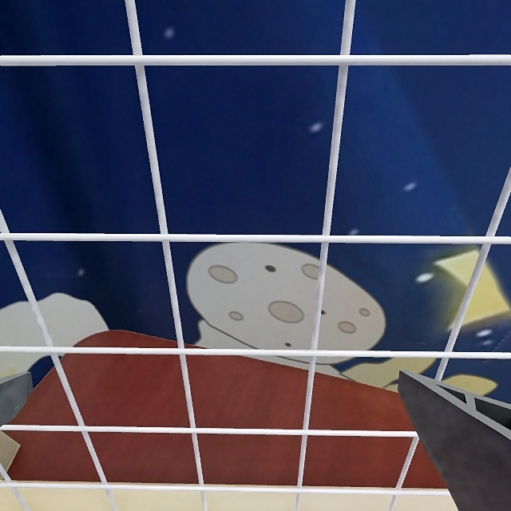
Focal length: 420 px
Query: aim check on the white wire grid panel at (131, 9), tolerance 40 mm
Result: Nope.
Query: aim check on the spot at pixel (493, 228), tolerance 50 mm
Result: Nope.
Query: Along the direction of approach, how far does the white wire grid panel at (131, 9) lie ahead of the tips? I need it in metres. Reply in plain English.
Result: The fingertips would draw even with the white wire grid panel at (131, 9) after a forward move of 0.028 m.
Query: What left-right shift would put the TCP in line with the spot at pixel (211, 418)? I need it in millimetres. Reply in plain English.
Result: The left-right offset of the spot at pixel (211, 418) with respect to the end effector is 26 mm left.
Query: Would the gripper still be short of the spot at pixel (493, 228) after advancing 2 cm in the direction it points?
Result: Yep.
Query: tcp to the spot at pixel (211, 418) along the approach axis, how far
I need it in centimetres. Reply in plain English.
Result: Counting only the direction the gripper points, the spot at pixel (211, 418) is ahead of the jaw tips by 20.9 cm.
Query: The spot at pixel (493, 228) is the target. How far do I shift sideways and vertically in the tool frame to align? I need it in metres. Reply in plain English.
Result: The in-plane displacement from the gripper axis to the spot at pixel (493, 228) amounts to 0.079 m right and 0.024 m up.
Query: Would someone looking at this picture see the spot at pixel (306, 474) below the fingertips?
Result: Yep.
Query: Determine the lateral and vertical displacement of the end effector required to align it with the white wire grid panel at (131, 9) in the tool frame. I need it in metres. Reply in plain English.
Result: The sideways and vertical offset from the gripper's axis to the white wire grid panel at (131, 9) is 0.020 m left and 0.077 m up.
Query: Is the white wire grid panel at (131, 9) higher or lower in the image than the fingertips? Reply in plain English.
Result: In the image, the white wire grid panel at (131, 9) appears higher than the fingertips.
